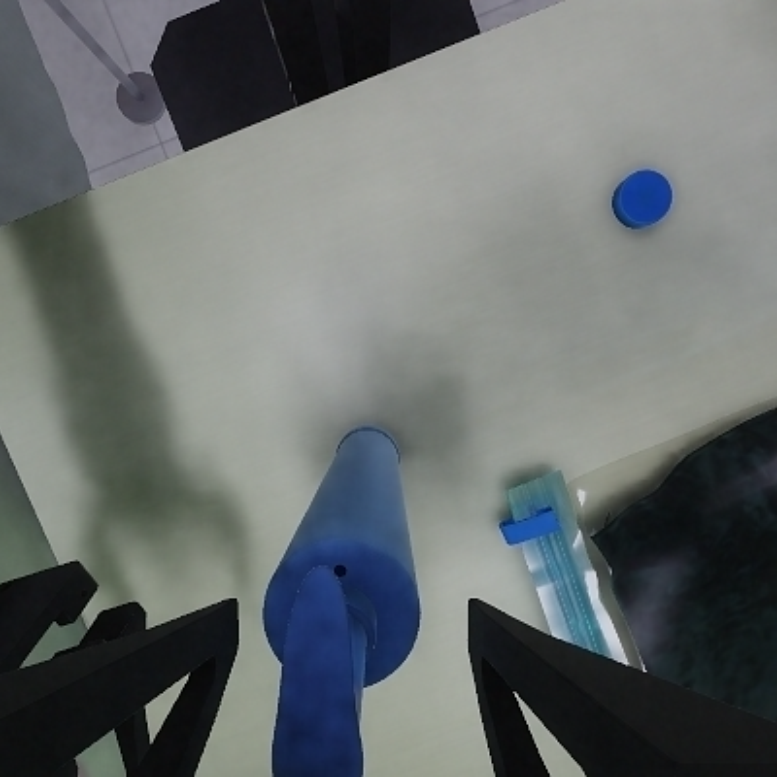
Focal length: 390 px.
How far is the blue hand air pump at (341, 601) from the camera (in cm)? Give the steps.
True size ~ 3.9 cm
Edge pixels: (264, 601), (419, 601)
Size in the image = 419 - 264 = 155 px
Distance from the camera = focal length * true size / size in the image = 390 * 3.9 / 155 = 9.8 cm
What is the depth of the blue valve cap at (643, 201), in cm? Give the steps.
True size ~ 3.6 cm
Edge pixels: (627, 177), (656, 221)
Size in the image = sqrt((656 - 627)**2 + (221 - 177)**2) = 53 px
Distance from the camera = focal length * true size / size in the image = 390 * 3.6 / 53 = 26.5 cm
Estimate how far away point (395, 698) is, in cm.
29.5
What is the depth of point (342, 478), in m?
0.152
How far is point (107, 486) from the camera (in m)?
0.285
